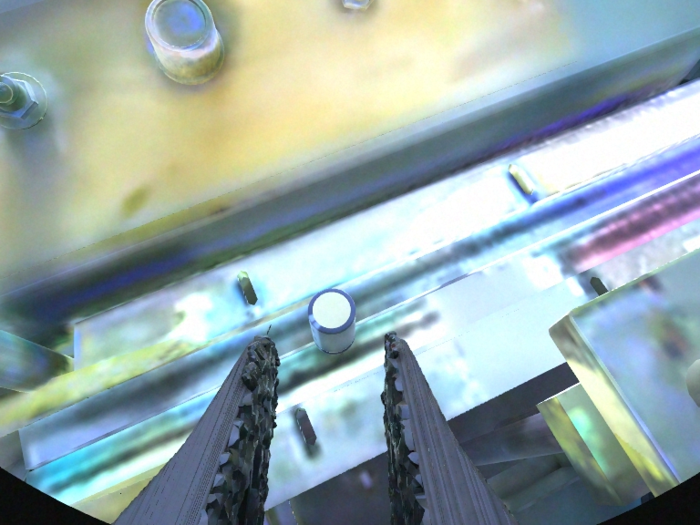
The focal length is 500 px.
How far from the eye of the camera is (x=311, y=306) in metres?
0.138

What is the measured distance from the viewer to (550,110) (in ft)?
0.642

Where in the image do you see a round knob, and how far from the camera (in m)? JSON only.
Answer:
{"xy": [176, 28], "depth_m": 0.143}

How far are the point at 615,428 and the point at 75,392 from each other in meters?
0.141

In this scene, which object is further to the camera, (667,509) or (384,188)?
(384,188)

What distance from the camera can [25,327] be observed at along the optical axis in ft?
0.557

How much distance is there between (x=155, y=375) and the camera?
15.5 cm

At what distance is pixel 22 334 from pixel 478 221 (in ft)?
0.531

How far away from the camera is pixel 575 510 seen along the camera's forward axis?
409 millimetres

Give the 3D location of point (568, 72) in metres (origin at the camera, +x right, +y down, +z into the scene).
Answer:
(0.080, -0.069, 0.183)

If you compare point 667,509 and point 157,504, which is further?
point 157,504

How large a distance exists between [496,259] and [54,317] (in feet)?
0.503

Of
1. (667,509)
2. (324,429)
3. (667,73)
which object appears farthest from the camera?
(667,73)

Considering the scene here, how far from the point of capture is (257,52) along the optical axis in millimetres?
165

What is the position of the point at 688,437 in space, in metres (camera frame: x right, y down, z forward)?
(0.051, 0.026, 0.076)

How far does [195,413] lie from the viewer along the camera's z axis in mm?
151

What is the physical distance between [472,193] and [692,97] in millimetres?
100

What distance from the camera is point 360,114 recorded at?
17.0cm
